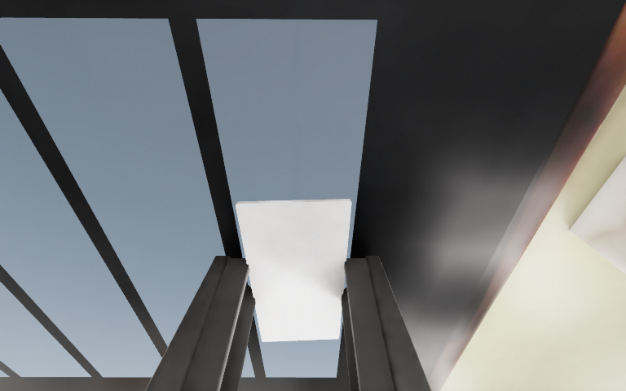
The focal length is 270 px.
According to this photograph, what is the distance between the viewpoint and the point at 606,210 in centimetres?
9.9

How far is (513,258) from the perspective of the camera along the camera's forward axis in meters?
0.105

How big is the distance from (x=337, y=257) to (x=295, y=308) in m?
0.032

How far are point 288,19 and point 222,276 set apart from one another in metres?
0.075

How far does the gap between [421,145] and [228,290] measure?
7.2 cm

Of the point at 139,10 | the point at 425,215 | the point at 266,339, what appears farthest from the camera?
the point at 266,339

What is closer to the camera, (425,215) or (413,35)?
(413,35)

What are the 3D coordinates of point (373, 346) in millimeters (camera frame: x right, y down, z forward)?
(16, 39, 70)

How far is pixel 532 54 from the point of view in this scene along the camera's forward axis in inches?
2.59

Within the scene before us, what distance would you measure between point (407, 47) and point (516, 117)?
3.7 cm

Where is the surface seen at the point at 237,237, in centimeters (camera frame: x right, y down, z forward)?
(-2.7, 1.5, 9.8)

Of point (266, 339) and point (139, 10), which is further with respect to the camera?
point (266, 339)

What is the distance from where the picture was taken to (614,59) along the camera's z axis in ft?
0.218

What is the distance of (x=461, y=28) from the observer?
0.063m

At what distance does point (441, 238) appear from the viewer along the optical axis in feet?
0.324

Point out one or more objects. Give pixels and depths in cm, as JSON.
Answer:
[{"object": "blue-grey strip", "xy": [27, 357], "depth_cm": 14.2}]

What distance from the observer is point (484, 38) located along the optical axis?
0.064m

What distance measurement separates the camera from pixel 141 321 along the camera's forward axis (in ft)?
0.418
